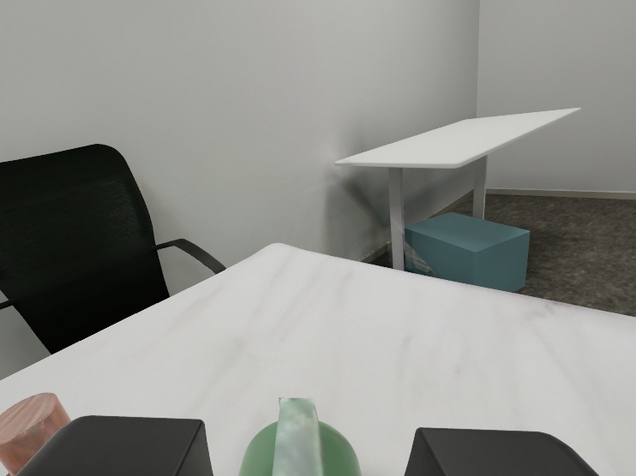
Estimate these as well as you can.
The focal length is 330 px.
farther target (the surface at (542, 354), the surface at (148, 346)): The surface at (148, 346).
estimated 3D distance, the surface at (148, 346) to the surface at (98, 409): 10.7 cm.
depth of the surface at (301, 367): 35.8 cm.
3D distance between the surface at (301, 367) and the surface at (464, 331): 18.7 cm.
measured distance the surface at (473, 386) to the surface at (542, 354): 8.4 cm.
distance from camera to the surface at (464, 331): 38.2 cm.
